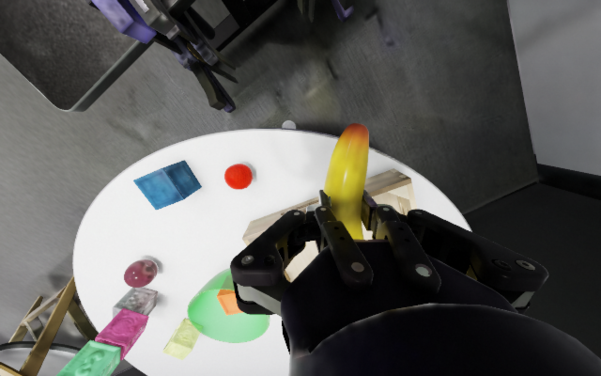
Camera-to-grey block at (135, 295) range in centimetres? Leave out the unit.
40.3
Say the depth of the yellow-green cube at (177, 347). [centimetres] Leave out the unit.
42.2
Find the real distance, not the image one, between the blue cube at (161, 188) and point (75, 205). [centimetres] Leave out the unit.
158.6
